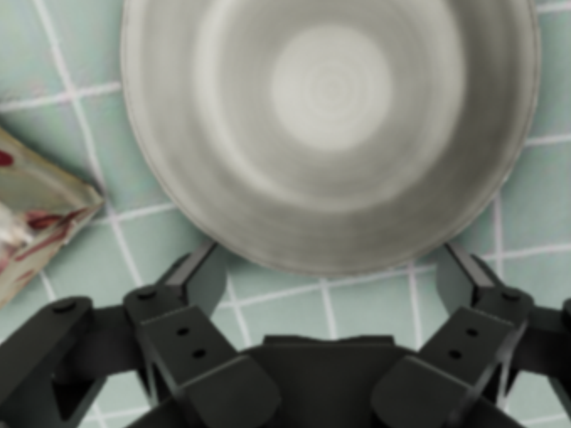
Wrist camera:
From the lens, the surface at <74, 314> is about 10.2 cm away.
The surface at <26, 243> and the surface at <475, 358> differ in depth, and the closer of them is the surface at <475, 358>.
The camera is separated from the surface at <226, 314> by 17.1 cm.
